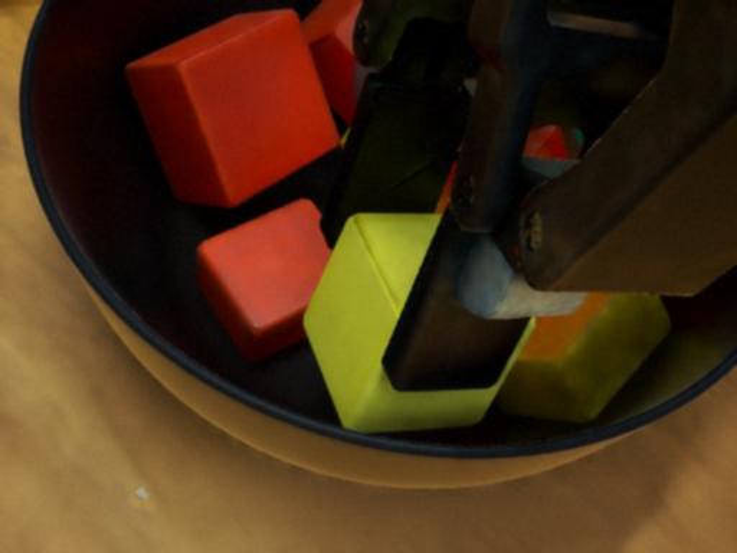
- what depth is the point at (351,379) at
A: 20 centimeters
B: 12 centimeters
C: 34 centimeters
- A
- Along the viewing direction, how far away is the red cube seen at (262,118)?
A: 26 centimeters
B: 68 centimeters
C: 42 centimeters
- A
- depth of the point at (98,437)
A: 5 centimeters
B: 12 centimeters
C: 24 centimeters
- C
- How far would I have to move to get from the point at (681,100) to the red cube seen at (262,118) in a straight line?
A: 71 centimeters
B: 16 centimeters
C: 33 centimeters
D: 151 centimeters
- B
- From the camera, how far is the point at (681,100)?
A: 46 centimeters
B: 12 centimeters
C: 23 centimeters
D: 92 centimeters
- B
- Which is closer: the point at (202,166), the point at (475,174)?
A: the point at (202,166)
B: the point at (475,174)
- B
